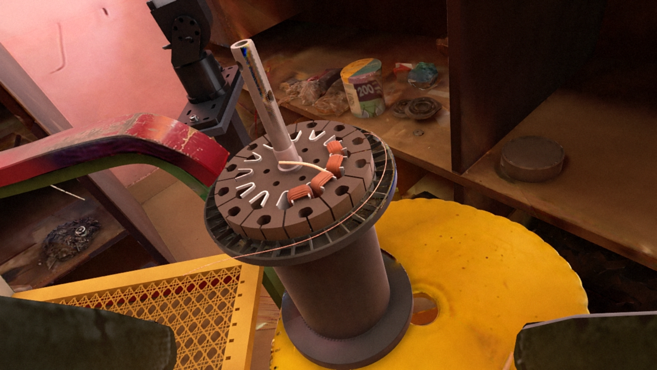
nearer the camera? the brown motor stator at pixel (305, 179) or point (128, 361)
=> Point (128, 361)
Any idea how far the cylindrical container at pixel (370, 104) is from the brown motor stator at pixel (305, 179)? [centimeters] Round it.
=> Roughly 51 cm
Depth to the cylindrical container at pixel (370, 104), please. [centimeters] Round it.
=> Roughly 73 cm
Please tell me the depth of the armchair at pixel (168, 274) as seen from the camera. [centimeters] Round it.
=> Roughly 47 cm
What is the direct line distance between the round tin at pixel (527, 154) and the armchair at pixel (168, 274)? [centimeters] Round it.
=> Roughly 54 cm
